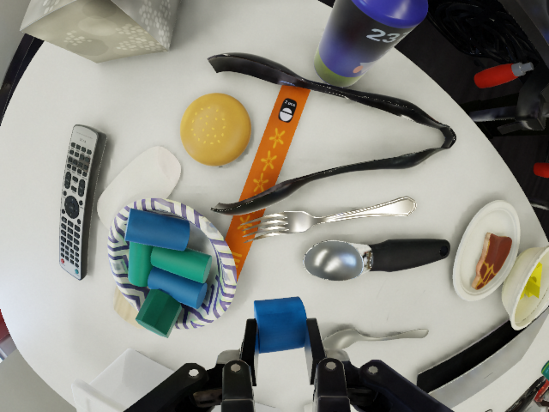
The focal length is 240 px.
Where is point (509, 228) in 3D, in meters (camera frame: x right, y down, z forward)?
(0.348, 0.034, 0.240)

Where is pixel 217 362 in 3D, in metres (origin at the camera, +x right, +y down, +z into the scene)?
(-0.027, 0.075, 0.098)

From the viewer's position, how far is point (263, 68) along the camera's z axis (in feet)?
0.683

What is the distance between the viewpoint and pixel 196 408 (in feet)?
0.269

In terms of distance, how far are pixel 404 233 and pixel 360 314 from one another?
113 mm

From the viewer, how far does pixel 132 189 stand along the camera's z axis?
0.241m

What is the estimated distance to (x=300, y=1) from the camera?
7.90 inches

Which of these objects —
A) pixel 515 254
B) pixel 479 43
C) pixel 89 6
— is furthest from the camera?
pixel 515 254

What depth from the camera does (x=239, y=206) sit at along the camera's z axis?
0.639 ft

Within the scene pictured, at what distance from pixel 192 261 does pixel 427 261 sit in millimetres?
253

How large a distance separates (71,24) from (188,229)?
8.91 inches

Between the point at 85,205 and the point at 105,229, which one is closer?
the point at 85,205

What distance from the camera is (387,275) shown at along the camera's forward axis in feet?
0.850

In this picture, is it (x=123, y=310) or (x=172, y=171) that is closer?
(x=172, y=171)

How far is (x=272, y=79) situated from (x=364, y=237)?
19.0 cm

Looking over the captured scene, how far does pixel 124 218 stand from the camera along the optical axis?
211 mm

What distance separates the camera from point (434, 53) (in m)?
0.852

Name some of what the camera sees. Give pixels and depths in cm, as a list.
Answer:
- toy steak [494, 262]: 24.0 cm
- remote control [77, 193]: 22.4 cm
- blue half-round block [281, 324]: 12.8 cm
- orange strip [276, 142]: 22.8 cm
- silver fork [391, 208]: 24.2 cm
